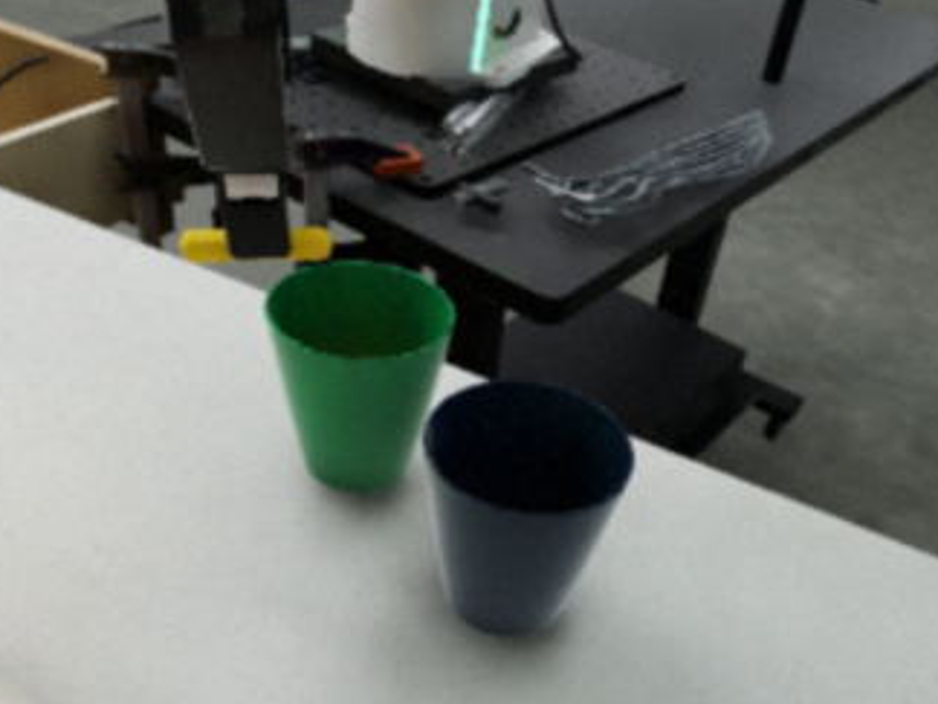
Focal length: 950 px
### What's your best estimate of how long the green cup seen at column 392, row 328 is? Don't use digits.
One hundred five millimetres.

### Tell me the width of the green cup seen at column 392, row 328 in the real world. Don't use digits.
Sixty-six millimetres.

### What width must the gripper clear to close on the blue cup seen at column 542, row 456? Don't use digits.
Seventy-one millimetres.

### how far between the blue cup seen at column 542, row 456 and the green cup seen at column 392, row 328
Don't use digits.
One hundred four millimetres.

